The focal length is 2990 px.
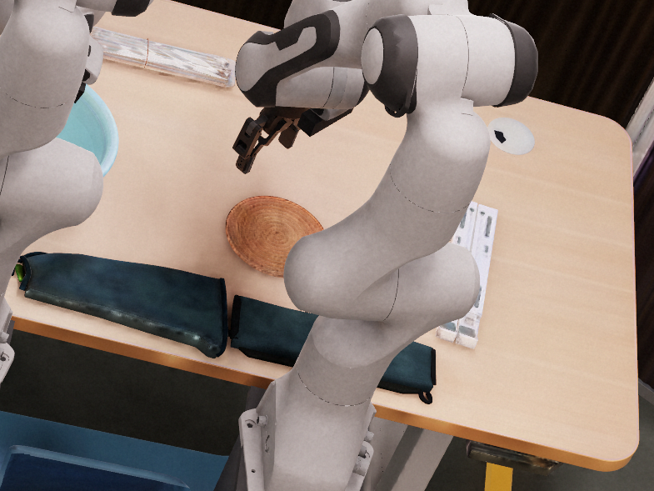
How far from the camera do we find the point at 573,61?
193.05 inches

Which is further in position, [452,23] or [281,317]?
[281,317]

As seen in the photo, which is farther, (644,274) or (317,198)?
(644,274)

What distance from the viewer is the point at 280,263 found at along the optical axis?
4225mm

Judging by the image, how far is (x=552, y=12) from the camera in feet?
16.05

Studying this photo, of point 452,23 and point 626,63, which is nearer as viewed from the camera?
point 452,23

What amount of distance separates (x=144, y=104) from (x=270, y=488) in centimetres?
72.0

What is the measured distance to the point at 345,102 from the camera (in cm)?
396.0

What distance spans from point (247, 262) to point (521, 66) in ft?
2.45

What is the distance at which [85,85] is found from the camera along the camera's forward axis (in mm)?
4043

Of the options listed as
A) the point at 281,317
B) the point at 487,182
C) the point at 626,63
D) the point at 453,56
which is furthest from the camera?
the point at 626,63

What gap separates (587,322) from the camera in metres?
4.34

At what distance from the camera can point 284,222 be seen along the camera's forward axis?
4284 mm

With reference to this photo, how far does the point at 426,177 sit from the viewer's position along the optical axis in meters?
3.58

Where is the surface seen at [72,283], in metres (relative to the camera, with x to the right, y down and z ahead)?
(-0.346, 0.052, 4.061)

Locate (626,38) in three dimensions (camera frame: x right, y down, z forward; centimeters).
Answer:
(48.1, -33.2, 480.4)

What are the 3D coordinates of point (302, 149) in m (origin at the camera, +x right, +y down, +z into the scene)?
(-0.037, -0.141, 4.403)

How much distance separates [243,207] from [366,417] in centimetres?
46.6

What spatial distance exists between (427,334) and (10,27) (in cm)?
97.2

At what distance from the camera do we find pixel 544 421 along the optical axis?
418.6 cm

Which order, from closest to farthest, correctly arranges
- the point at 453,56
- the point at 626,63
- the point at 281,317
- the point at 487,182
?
1. the point at 453,56
2. the point at 281,317
3. the point at 487,182
4. the point at 626,63

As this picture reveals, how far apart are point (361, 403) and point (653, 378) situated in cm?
131.5

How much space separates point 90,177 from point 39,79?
0.743 ft
